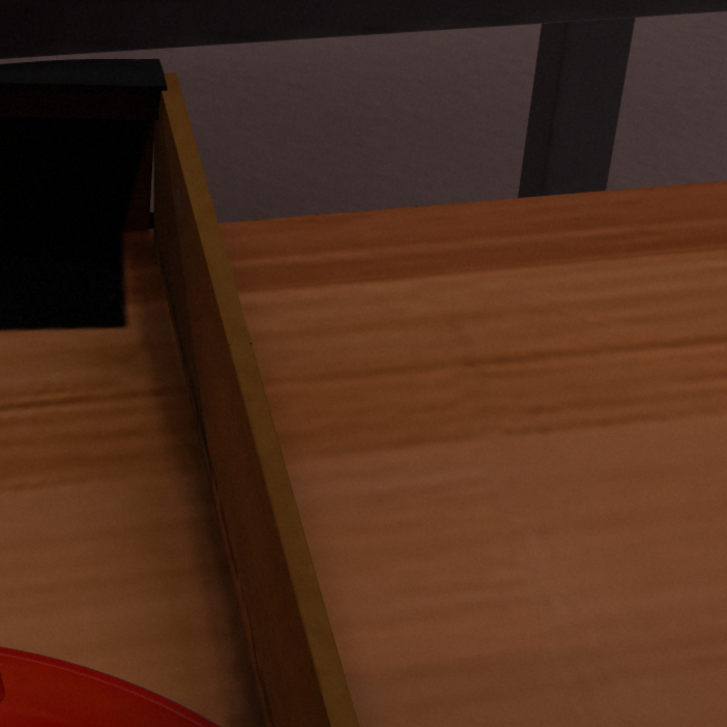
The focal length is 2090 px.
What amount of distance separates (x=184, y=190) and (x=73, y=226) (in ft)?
0.12

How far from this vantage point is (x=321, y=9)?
0.40 meters

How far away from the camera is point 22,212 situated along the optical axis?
10.56 inches

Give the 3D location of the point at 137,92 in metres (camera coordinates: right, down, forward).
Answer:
(-0.027, -0.033, 0.252)

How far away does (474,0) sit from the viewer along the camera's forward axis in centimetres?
40.6

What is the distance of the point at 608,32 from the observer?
114.0cm

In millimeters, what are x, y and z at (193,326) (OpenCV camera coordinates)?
(-20, -4, 241)

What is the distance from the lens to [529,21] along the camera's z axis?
41.2 cm

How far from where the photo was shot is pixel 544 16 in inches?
16.23

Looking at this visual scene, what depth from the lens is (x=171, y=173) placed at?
0.25 metres

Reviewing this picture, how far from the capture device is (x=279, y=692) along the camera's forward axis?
20.3cm

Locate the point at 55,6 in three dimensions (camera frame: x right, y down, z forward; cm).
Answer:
(-5.7, -6.6, 38.7)

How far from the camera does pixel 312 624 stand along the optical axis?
0.19 m
